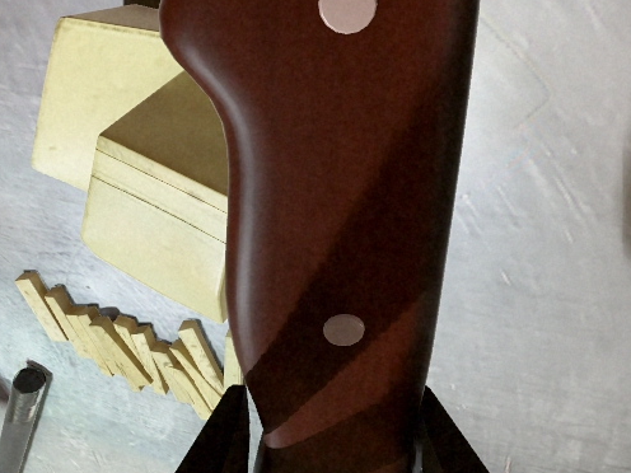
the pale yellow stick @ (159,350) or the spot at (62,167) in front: The spot at (62,167).
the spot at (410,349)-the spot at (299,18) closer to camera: The spot at (299,18).
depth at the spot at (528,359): 0.325 metres.
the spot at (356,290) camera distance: 0.081 metres.
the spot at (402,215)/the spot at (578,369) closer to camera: The spot at (402,215).
